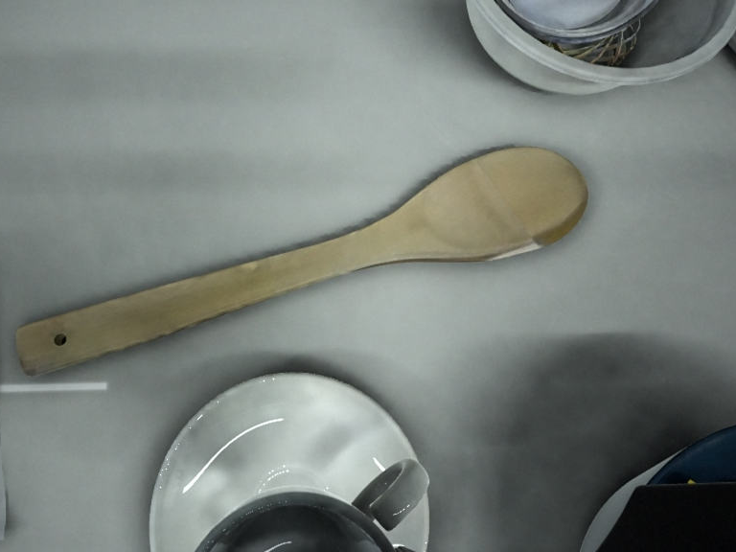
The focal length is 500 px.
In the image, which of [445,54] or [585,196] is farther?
[445,54]

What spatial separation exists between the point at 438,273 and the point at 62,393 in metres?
0.197

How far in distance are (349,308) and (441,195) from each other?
7.9cm

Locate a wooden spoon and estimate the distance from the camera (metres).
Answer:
[504,212], 0.275 metres

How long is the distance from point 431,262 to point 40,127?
8.80 inches

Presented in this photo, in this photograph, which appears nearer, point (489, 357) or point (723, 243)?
point (489, 357)

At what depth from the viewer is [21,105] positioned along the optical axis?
0.838 feet

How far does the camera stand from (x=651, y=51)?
306mm

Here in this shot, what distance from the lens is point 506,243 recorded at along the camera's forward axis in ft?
0.881

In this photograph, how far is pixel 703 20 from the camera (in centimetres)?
28.1

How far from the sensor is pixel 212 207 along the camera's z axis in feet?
0.848

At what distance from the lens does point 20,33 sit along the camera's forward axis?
0.869 ft

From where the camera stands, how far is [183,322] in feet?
0.769

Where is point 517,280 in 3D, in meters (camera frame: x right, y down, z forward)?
(0.080, 0.002, 0.275)

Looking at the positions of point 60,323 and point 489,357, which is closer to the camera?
point 60,323

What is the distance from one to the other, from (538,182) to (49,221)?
261mm

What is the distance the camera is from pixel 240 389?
0.724ft

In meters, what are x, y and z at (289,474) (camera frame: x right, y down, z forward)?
(-0.037, 0.093, 0.229)
